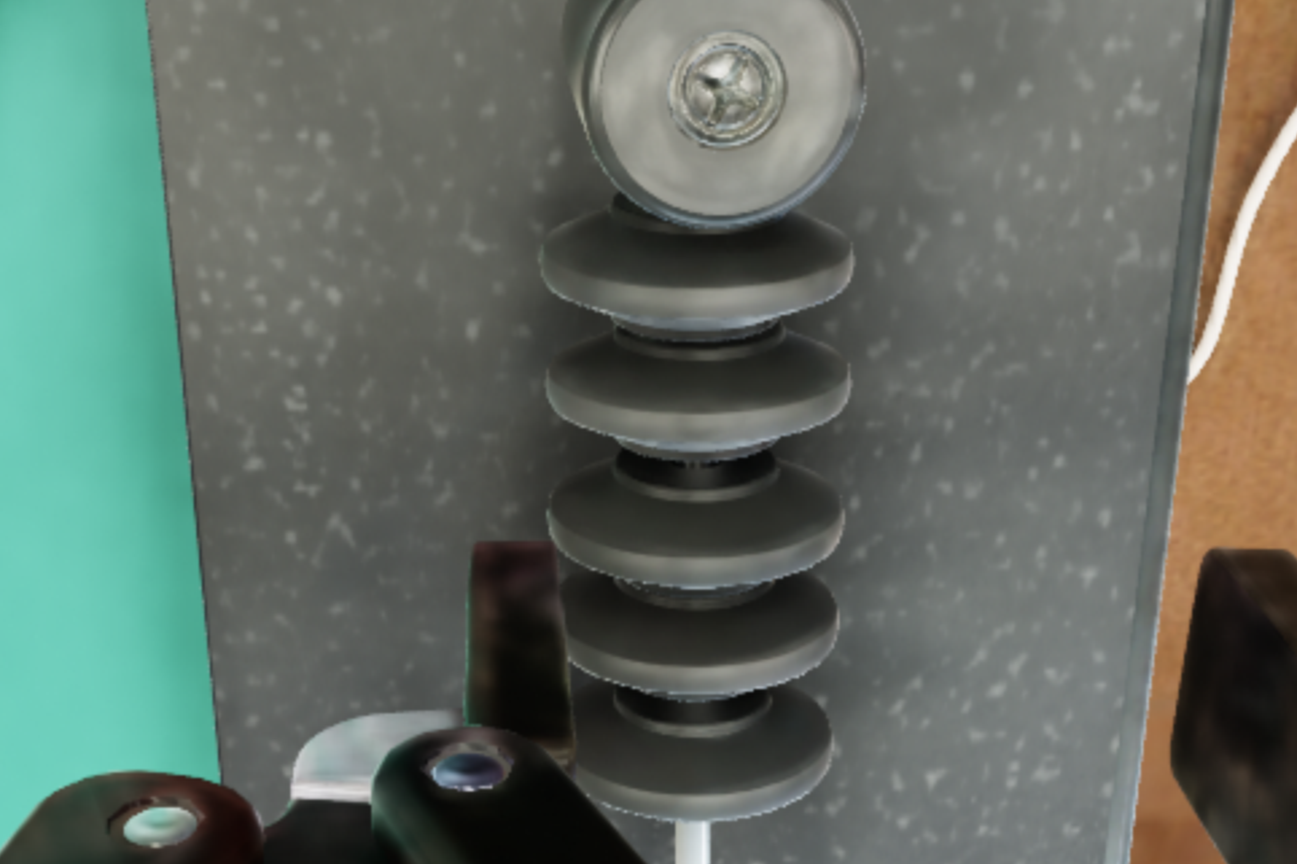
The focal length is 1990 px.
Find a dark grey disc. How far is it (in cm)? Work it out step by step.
Location: (639, 534)
Edge pixels: (549, 520), (842, 525)
Size in pixels = sqrt((842 - 549)**2 + (525 - 520)**2) = 293 px
Physical size ~ 3.0 cm
Depth = focal length * physical size / size in pixels = 1990 * 3.0 / 293 = 20.4 cm
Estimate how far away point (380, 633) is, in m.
0.241
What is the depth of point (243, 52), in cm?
21.2
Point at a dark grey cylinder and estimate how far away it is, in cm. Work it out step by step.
Location: (690, 79)
Edge pixels: (570, 86), (865, 86)
Size in pixels = 865 - 570 = 295 px
Physical size ~ 2.7 cm
Depth = focal length * physical size / size in pixels = 1990 * 2.7 / 295 = 18.2 cm
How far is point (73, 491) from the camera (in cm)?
35.5
